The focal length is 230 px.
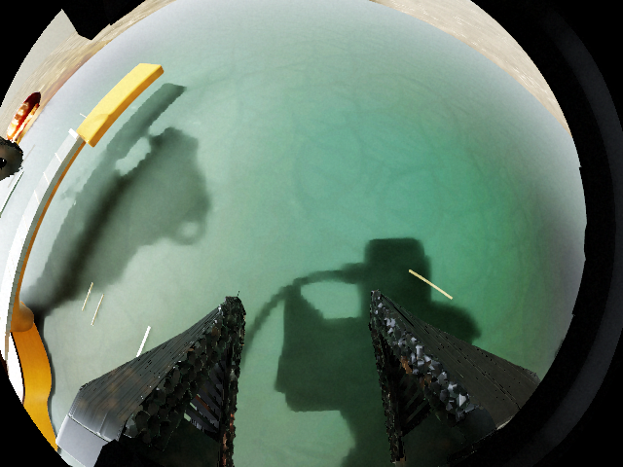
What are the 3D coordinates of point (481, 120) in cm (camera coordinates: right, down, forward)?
(22.3, -14.9, 22.1)

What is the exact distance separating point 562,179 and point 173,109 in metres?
0.571

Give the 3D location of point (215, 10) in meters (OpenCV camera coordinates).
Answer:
(-0.210, -0.490, 0.306)

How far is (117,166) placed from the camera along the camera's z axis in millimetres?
185

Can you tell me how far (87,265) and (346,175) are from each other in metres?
0.269

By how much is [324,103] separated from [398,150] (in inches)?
3.46

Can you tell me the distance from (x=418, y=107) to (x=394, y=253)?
174 millimetres

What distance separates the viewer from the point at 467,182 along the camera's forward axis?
0.190 metres

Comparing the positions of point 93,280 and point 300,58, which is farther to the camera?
point 300,58

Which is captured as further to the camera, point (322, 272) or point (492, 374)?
point (322, 272)

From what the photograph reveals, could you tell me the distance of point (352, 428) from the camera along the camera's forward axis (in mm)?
129

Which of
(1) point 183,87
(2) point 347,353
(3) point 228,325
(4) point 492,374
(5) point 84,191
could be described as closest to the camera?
(4) point 492,374

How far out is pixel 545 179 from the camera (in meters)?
0.204

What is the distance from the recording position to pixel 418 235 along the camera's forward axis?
0.173 meters

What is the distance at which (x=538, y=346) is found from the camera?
0.143 m

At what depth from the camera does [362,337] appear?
15.0cm

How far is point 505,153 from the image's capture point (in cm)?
20.8

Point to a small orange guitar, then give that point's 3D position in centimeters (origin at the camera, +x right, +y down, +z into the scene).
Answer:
(100,116), at (-21.9, -12.2, 14.6)
